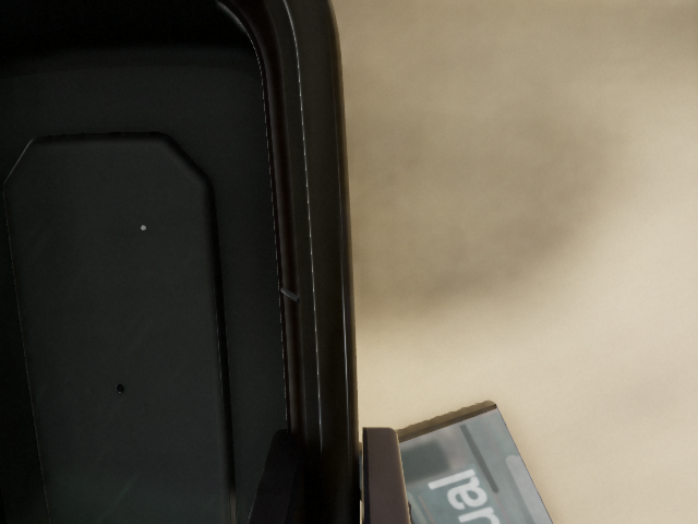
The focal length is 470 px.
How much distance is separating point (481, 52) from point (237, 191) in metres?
0.084

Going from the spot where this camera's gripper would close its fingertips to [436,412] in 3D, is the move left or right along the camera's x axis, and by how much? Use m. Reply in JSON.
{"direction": "right", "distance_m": 0.034}

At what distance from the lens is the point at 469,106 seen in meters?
0.145

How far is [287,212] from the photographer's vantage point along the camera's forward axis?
0.082m

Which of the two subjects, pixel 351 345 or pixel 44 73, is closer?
pixel 351 345

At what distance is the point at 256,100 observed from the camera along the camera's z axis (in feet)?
0.377

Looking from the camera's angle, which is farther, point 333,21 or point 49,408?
point 49,408

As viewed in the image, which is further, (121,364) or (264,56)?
(121,364)

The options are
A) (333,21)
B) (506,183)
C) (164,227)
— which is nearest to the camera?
(333,21)

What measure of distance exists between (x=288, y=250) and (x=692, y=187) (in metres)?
0.124

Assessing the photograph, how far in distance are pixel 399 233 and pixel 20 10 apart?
0.112m

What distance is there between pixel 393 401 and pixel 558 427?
56mm

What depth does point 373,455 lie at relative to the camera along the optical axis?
88mm

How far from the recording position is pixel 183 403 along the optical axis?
0.132 meters

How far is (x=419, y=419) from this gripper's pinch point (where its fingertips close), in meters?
0.072

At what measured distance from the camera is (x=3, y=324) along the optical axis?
14.3cm

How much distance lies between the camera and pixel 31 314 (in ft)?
0.451

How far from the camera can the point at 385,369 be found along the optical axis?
0.547 feet

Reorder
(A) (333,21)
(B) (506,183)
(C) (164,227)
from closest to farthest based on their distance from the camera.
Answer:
(A) (333,21) < (C) (164,227) < (B) (506,183)

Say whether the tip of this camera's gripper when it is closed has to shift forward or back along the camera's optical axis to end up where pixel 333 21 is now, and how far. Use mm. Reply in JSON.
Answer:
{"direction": "back", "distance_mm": 33}

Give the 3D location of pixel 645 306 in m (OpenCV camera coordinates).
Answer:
(0.091, 0.014, 0.146)

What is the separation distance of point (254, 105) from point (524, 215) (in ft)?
0.287

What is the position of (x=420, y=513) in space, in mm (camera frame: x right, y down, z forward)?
(26, 90, 169)

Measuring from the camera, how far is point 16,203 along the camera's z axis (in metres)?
0.132

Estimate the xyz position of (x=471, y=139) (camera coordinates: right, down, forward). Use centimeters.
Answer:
(3.8, -3.8, 14.7)

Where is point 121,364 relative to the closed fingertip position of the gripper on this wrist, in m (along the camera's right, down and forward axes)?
(-0.061, -0.016, 0.033)
